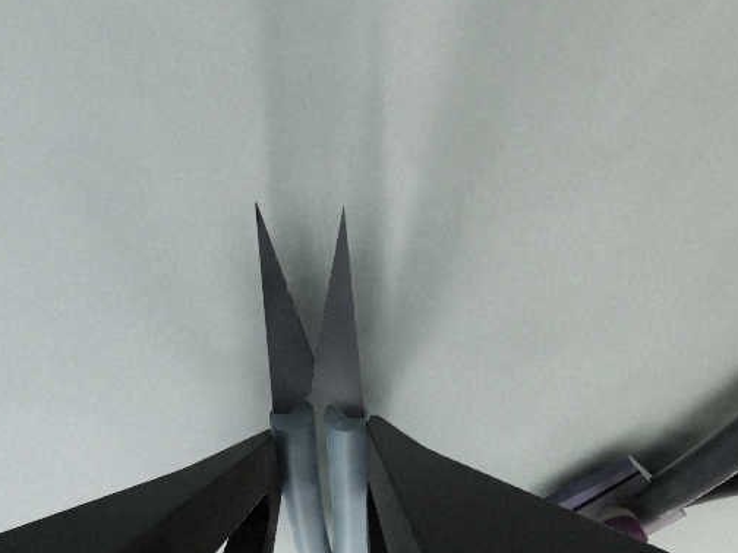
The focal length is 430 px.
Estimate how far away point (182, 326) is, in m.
0.089
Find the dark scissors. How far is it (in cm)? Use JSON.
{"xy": [706, 470], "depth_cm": 9.6}
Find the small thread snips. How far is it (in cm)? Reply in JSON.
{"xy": [337, 359], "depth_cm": 7.6}
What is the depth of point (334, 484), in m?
0.092
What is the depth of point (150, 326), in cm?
8.9
